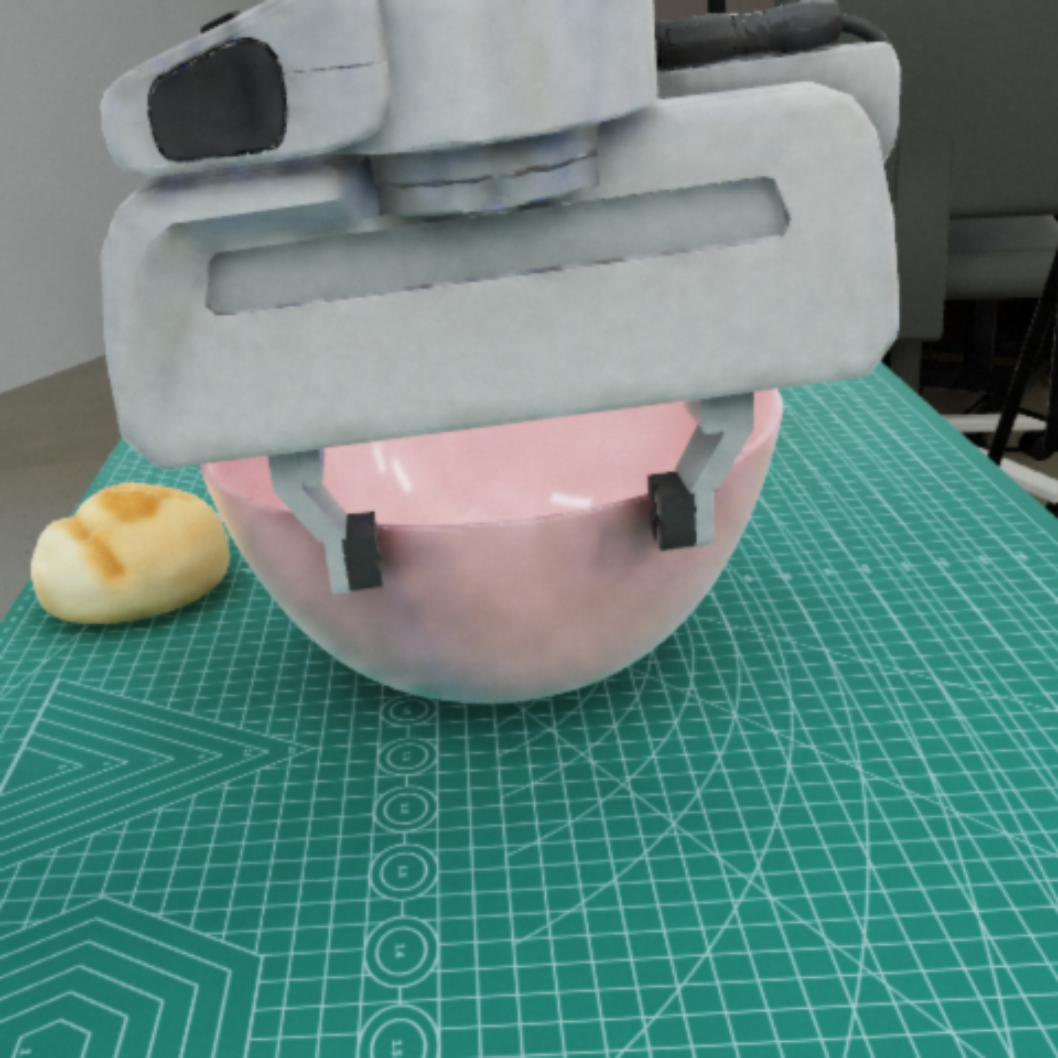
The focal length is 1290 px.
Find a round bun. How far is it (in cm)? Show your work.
Pixel: (135, 554)
Endpoints: (111, 487), (144, 619)
Size in pixels = √((144 − 111)² + (619 − 487)²) = 136 px
Actual size ≈ 5.9 cm
Distance from the camera = focal length × actual size / size in pixels = 1290 × 5.9 / 136 = 56.0 cm
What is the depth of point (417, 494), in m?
0.547
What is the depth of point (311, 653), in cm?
50.3
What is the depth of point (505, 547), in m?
0.368
